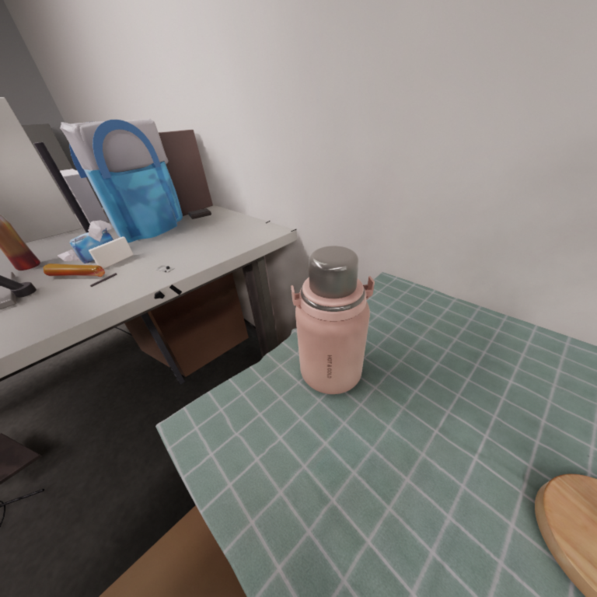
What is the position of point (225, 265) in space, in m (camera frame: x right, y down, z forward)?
(-0.207, -0.094, 0.705)

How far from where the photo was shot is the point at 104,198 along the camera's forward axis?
0.76m

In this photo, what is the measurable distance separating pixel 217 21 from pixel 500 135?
0.82 m

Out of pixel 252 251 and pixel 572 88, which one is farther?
pixel 252 251

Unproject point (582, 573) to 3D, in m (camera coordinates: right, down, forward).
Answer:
(0.249, 0.241, 0.217)

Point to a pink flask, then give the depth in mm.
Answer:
(325, 367), 352 mm

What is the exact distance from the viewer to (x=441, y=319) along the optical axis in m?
0.52

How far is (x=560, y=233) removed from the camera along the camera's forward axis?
0.40 meters

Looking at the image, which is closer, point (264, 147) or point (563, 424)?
point (563, 424)

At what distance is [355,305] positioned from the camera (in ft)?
1.01

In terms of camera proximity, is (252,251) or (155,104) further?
(155,104)

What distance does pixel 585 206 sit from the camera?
0.37 metres

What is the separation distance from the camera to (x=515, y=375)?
398 mm

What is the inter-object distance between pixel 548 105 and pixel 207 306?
1.27 metres

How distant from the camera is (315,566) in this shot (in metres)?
0.24

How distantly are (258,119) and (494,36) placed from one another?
59.3cm

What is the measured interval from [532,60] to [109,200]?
1007mm

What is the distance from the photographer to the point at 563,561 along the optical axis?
229mm
